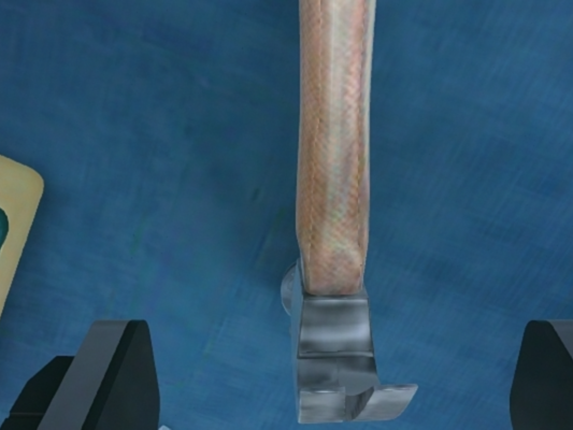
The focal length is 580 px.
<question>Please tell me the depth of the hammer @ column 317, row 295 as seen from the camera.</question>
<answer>5.7 in</answer>
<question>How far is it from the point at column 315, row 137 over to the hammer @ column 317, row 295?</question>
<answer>1.6 in</answer>
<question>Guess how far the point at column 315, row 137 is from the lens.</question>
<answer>5.2 in</answer>
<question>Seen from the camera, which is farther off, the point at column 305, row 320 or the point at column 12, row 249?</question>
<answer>the point at column 12, row 249</answer>
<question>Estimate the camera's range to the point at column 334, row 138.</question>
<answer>5.1 in</answer>
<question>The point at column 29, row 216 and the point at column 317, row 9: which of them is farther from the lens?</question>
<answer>the point at column 29, row 216</answer>
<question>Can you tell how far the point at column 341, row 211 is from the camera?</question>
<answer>5.3 in</answer>
